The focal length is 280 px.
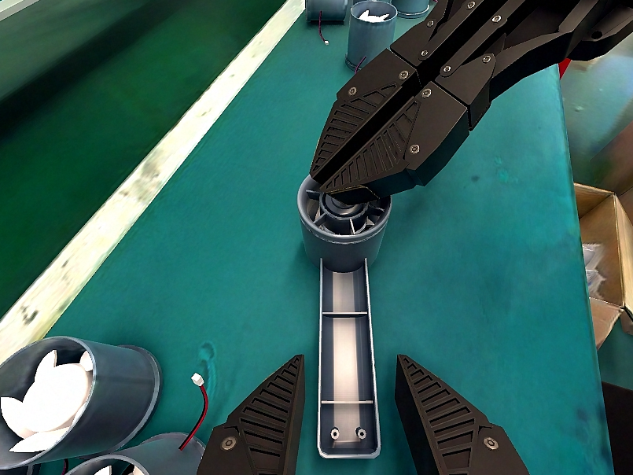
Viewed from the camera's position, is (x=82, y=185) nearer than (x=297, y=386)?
No

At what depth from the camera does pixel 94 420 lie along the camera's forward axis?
14.0cm

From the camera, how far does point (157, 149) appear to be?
0.969 feet

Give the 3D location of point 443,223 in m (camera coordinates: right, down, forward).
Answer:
(0.110, -0.012, 0.237)

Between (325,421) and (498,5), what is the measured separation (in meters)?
0.23

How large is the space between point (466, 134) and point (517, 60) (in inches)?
1.34

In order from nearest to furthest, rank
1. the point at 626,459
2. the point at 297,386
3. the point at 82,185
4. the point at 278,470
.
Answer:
the point at 278,470 → the point at 297,386 → the point at 82,185 → the point at 626,459

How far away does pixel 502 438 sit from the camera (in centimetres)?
9.7

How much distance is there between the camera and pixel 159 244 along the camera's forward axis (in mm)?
241

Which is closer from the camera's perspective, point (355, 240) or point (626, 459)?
point (355, 240)

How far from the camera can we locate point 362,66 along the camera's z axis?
344mm

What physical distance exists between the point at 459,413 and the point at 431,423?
0.044 feet

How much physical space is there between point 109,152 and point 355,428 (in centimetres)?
34.3

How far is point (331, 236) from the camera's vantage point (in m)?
0.17

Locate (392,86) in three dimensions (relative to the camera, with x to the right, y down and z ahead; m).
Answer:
(0.039, -0.077, 0.142)

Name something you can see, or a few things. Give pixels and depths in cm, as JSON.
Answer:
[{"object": "gray housing", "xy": [344, 323], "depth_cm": 18.9}]

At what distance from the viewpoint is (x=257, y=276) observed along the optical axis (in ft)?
0.73

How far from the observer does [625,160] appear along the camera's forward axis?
0.97 metres
